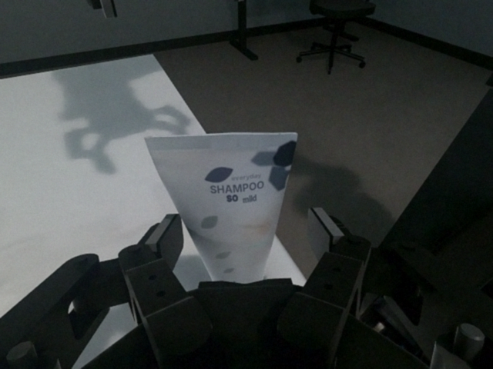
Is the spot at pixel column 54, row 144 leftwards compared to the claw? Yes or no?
yes

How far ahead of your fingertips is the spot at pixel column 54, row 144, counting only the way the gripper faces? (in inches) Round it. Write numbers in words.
nine inches

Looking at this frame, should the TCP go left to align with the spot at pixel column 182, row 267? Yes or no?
yes

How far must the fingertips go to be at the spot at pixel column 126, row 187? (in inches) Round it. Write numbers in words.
eight inches

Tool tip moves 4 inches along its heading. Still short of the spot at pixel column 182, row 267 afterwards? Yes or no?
no

